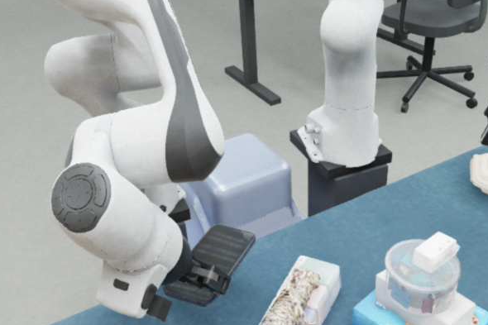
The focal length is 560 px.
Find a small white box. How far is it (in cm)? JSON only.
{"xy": [441, 254], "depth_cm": 79.2}
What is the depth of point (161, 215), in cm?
66.4
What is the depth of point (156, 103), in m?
0.639
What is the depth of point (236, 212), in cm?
128.1
